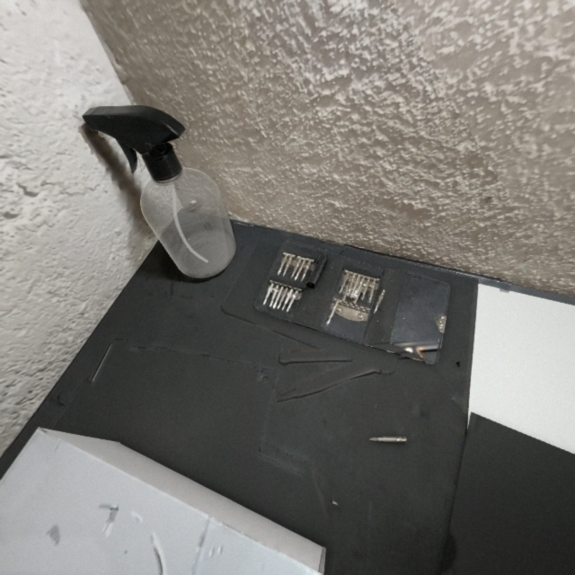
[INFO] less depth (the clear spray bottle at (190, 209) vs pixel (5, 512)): Pixel (5, 512)
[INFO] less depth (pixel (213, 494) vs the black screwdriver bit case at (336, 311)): Pixel (213, 494)
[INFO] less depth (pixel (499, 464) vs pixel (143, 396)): Pixel (499, 464)
